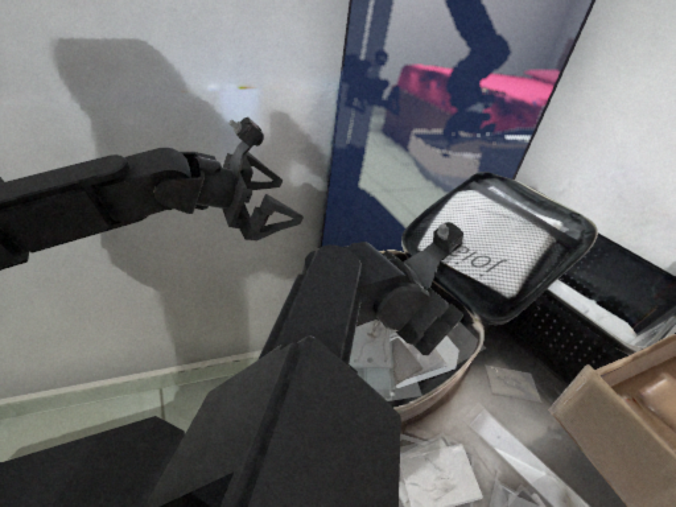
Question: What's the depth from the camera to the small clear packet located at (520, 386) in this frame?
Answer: 53.0 centimetres

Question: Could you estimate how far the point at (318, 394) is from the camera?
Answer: 18.6 centimetres

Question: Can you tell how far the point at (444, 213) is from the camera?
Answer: 60.1 centimetres

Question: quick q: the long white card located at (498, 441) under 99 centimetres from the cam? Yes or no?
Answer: Yes

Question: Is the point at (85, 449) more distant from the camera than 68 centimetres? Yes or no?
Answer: Yes

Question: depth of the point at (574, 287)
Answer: 67.1 centimetres

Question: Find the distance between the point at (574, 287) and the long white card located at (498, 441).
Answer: 34.0 centimetres

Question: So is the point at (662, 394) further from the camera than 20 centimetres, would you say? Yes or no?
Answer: Yes

